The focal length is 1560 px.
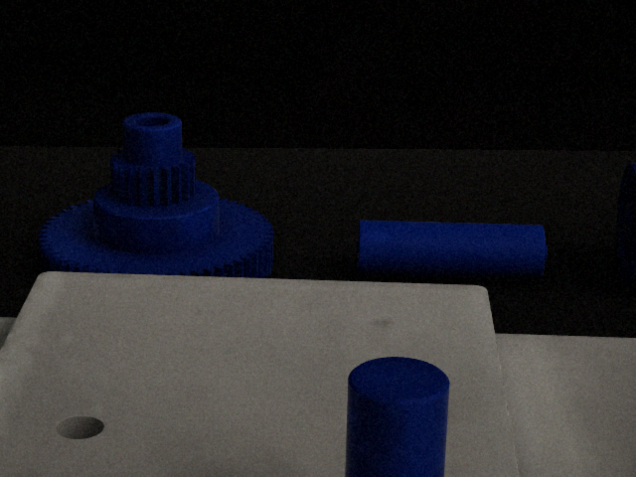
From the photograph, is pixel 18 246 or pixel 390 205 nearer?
pixel 18 246

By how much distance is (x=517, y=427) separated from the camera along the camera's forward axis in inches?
12.98

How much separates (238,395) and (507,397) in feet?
0.215

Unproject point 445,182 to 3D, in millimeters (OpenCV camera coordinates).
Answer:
(40, -18, 492)

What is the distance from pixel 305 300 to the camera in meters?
0.355

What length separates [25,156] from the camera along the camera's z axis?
1.661 ft

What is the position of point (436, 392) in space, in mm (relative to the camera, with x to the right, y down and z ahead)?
(18, 23, 238)

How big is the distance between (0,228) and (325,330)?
5.65 inches

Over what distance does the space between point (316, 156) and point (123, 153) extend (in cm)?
11.4

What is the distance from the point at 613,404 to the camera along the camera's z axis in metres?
0.340

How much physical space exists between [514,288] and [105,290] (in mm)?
116

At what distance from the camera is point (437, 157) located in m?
0.514

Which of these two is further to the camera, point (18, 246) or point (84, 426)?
point (18, 246)

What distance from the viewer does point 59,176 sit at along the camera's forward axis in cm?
48.9

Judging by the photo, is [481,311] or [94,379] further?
[481,311]

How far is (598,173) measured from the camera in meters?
0.503

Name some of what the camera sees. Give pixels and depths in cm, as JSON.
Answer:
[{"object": "blue cylinder peg", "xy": [388, 399], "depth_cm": 23.5}, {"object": "thin blue rod", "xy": [449, 247], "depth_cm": 41.1}]

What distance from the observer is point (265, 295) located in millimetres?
357
